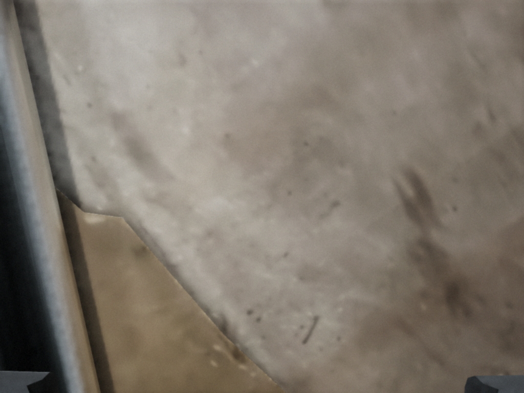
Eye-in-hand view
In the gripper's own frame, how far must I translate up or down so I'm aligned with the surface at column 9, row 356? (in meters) For the arm to point straight at the surface at column 9, row 356, its up/down shift in the tool frame is 0.041 metres down.
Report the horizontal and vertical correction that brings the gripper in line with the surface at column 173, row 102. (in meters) 0.048 metres left and 0.083 metres up should do it.
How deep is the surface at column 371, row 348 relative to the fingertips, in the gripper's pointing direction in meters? I'd say 0.186 metres.
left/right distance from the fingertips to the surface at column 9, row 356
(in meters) My estimate is 0.113 metres left.
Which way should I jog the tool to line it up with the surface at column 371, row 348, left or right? Right, no doubt.
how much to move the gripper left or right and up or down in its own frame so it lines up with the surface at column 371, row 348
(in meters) To line the gripper up with the surface at column 371, row 348 in its own frame, it should move 0.072 metres right and 0.067 metres down.
